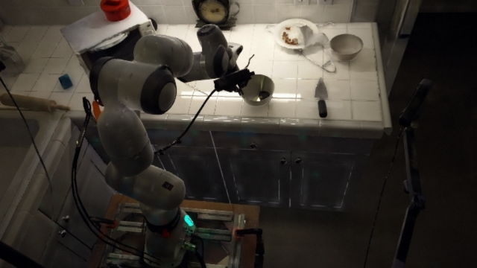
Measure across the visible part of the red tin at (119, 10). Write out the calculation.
True span: about 12.0 cm
Edge pixels: (102, 10), (130, 10)
Span in pixels = 130 - 102 = 28 px
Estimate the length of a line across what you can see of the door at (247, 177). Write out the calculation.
True span: about 33.9 cm
Edge pixels: (222, 176), (289, 179)
Span in pixels = sqrt((289 - 222)^2 + (179 - 176)^2) = 67 px
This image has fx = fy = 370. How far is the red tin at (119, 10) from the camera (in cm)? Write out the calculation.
Depth = focal length * true span / span in pixels = 370 * 12.0 / 28 = 158.6 cm
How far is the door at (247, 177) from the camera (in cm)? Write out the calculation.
Depth = focal length * true span / span in pixels = 370 * 33.9 / 67 = 187.2 cm
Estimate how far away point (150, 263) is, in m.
1.281
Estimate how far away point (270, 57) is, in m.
1.697
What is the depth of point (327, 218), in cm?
219.4
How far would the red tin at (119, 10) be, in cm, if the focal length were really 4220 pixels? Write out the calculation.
Depth = focal length * true span / span in pixels = 4220 * 12.0 / 28 = 1808.6 cm
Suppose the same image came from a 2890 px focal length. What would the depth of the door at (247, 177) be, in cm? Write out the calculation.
Depth = focal length * true span / span in pixels = 2890 * 33.9 / 67 = 1462.3 cm
